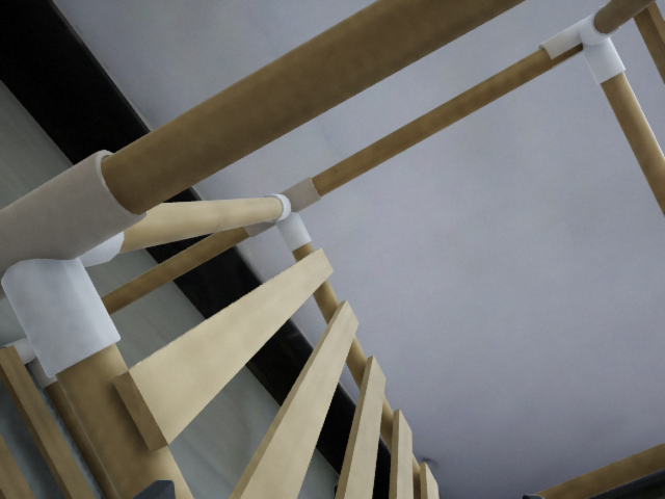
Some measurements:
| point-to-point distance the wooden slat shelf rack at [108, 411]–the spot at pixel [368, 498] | 18.3 cm |
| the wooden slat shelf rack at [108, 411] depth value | 15.6 cm |
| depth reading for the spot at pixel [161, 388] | 16.6 cm |
